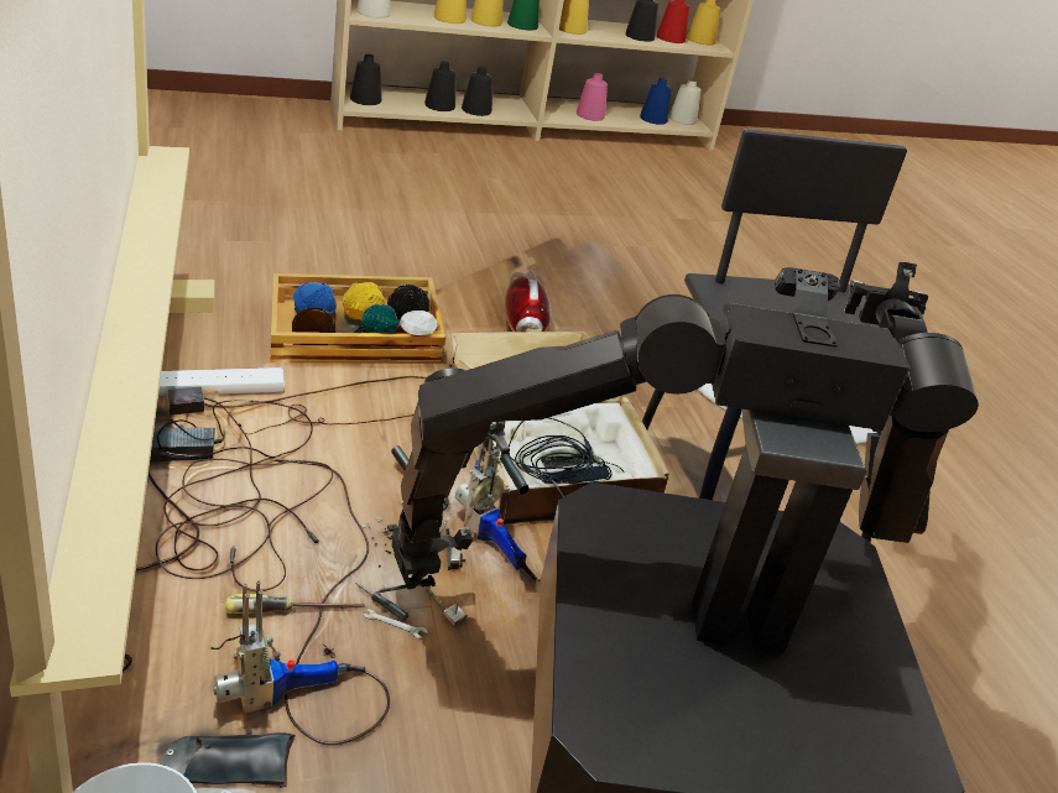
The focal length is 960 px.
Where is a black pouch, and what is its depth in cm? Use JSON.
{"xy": [227, 751], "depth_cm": 149.6}
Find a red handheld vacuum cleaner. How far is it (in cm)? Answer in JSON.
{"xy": [536, 307], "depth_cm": 261.0}
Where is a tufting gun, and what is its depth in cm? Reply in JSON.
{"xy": [478, 507], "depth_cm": 196.7}
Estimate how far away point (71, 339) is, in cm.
135.8
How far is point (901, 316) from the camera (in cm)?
177.2
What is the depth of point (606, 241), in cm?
330.6
